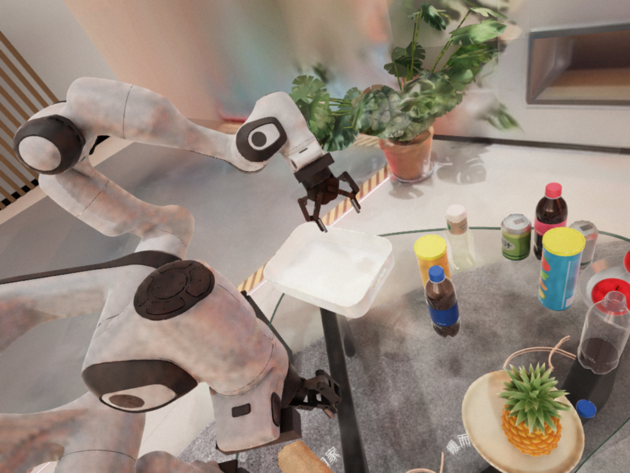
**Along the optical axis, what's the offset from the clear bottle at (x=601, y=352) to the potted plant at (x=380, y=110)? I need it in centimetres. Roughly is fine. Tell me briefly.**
Approximately 66 cm.

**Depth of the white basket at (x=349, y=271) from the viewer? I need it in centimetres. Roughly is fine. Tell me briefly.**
Roughly 113 cm.

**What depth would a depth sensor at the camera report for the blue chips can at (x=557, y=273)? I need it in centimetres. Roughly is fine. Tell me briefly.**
It's about 76 cm away.

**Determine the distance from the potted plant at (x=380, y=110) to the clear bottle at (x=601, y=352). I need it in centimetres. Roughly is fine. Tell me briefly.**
Roughly 97 cm in a straight line.

